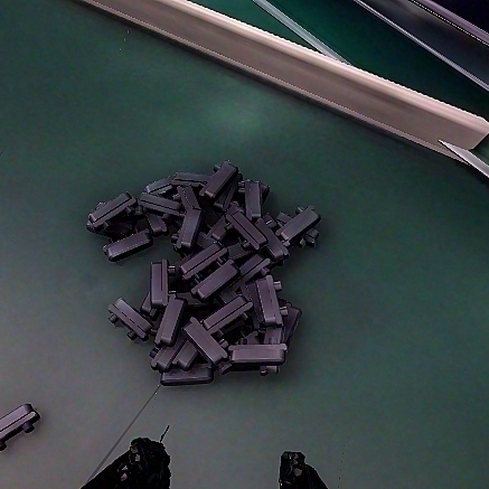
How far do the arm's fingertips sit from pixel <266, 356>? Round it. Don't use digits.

five centimetres

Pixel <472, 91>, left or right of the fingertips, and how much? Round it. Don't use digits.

right five centimetres

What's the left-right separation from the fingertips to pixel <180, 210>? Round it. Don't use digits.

left two centimetres

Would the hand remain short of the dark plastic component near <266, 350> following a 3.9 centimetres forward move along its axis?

yep

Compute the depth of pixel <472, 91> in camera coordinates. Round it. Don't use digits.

seventeen centimetres

